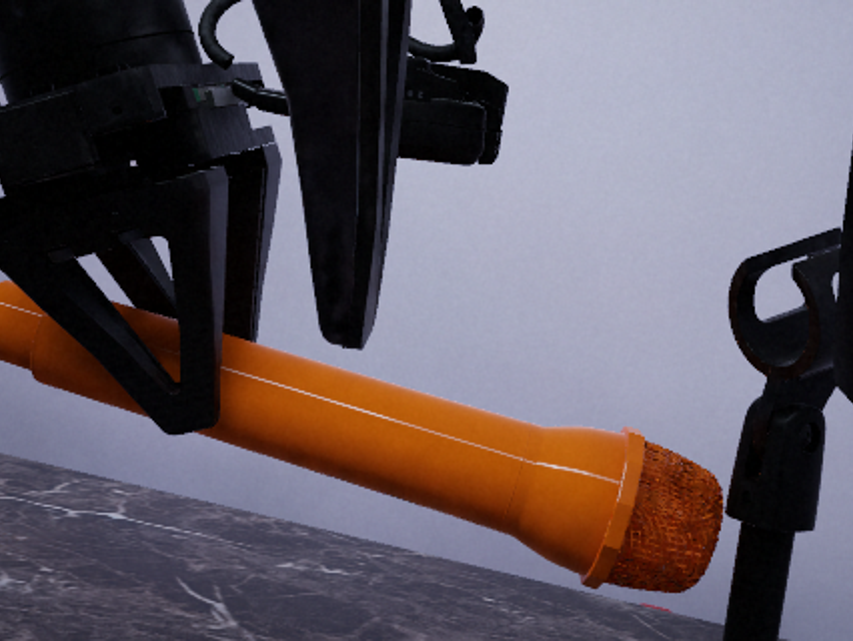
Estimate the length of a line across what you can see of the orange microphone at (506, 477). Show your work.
True span: about 15.3 cm
Endpoints: (220, 395), (718, 538)
Span in pixels = sqrt((718 - 220)^2 + (538 - 395)^2) = 518 px
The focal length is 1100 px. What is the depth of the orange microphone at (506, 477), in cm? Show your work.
Depth = focal length * true span / span in pixels = 1100 * 15.3 / 518 = 32.5 cm
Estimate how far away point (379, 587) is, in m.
0.65
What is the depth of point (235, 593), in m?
0.60
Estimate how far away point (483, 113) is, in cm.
30.3
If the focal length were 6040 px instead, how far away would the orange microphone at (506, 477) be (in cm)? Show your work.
Depth = focal length * true span / span in pixels = 6040 * 15.3 / 518 = 178.4 cm
